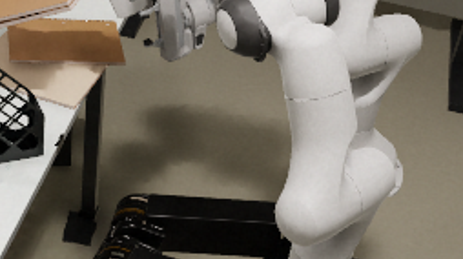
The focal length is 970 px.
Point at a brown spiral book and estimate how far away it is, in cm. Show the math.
Pixel: (51, 48)
Opposite edges: (9, 40), (119, 42)
Size in pixels = sqrt((119 - 9)^2 + (42 - 40)^2) = 110 px
True size ≈ 26.0 cm
Depth = focal length * true size / size in pixels = 970 * 26.0 / 110 = 229.3 cm
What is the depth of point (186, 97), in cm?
349.3
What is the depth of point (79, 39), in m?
2.333
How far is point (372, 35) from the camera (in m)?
1.984
